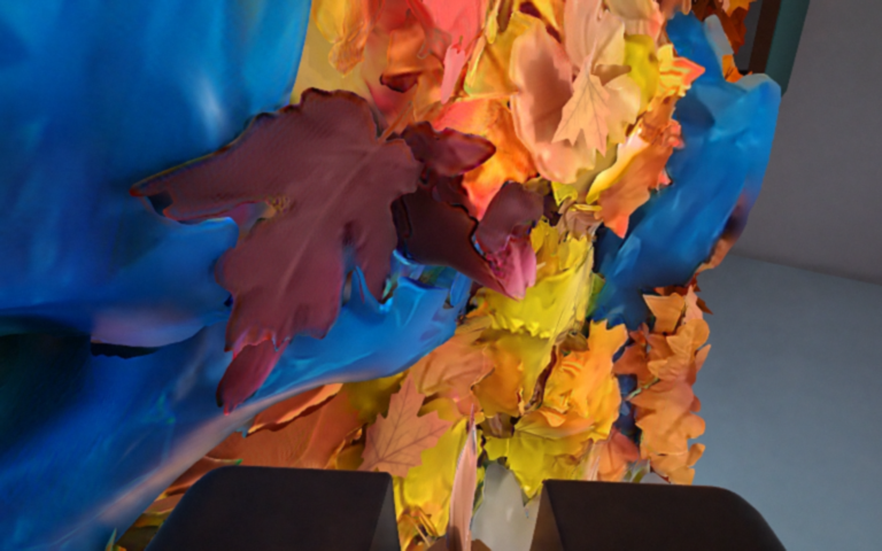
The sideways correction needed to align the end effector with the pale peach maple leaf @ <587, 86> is 5.9 cm right.
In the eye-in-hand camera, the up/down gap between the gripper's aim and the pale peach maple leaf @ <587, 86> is 13.4 cm up.
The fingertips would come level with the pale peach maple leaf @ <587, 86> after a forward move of 14.9 cm.
